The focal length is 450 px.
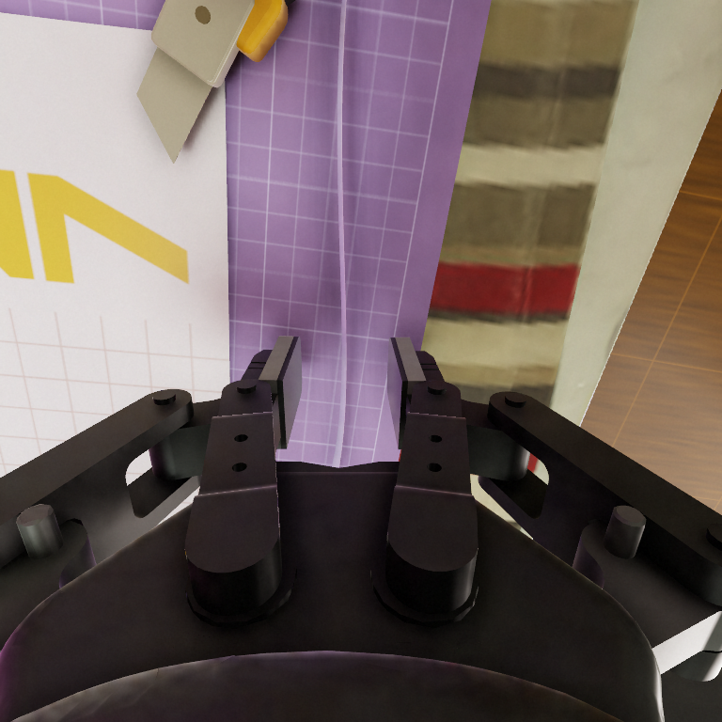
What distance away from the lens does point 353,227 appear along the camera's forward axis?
0.509ft

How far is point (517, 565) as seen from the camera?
6.7 cm

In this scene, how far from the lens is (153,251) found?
15.6 cm

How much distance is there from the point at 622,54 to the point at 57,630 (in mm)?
191

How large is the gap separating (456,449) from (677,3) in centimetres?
15.3

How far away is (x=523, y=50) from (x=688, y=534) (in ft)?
0.45

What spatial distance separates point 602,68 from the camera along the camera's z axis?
0.14m

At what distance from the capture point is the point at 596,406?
1392 mm

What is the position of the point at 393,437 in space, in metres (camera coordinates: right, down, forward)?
(0.014, 0.032, 0.190)

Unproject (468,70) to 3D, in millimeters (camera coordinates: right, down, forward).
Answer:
(33, -88, 137)

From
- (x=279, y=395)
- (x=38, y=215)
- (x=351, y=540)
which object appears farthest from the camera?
(x=38, y=215)

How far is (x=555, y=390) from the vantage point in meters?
0.19

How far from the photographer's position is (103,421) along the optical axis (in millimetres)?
99

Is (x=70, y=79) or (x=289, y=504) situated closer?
(x=289, y=504)

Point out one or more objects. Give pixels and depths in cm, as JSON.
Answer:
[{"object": "thin paper strip", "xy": [344, 343], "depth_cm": 16.1}]

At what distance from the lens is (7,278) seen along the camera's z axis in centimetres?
15.9

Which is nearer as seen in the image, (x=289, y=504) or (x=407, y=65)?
(x=289, y=504)

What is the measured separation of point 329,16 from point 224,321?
10.1cm
